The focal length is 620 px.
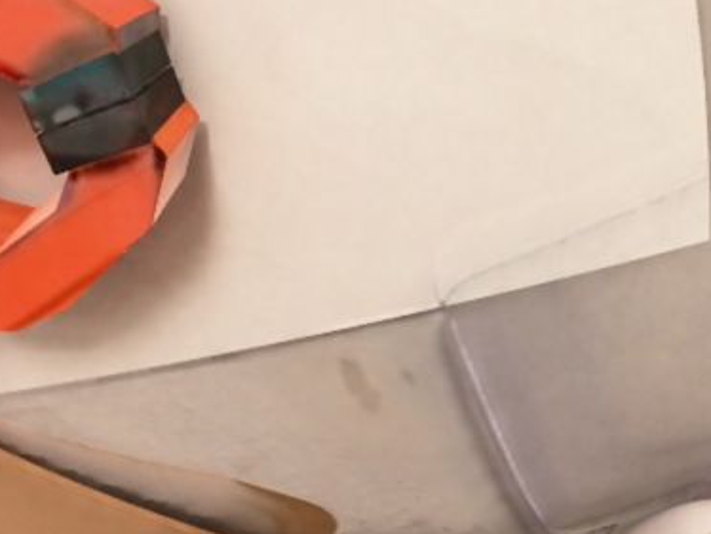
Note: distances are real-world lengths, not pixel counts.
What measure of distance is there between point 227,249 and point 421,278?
0.040 meters

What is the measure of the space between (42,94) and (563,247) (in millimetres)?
101

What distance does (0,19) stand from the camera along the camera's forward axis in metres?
0.078

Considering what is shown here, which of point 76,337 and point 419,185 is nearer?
point 419,185

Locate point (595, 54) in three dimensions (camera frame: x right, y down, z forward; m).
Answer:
(0.043, -0.038, 0.101)

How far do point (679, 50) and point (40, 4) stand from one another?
0.354 feet

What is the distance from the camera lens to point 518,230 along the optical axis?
121 millimetres

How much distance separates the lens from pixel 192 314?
5.33 inches

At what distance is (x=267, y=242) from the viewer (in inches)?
4.90

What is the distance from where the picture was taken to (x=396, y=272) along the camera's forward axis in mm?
127

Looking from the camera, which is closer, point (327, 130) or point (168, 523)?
point (327, 130)

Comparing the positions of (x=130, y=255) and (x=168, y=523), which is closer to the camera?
(x=130, y=255)

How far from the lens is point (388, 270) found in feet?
0.417

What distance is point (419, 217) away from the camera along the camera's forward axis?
0.120 m

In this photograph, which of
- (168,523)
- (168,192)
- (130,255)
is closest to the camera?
(168,192)

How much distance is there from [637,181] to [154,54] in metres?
0.093

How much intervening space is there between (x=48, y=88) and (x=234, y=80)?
3.4cm

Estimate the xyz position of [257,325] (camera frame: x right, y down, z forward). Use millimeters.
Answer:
(-22, 13, 136)

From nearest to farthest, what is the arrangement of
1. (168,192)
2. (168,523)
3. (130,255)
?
(168,192)
(130,255)
(168,523)

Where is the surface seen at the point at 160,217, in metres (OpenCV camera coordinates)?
(-0.040, -0.010, 0.122)

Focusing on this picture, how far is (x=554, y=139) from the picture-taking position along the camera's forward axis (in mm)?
110

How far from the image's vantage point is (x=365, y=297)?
131mm
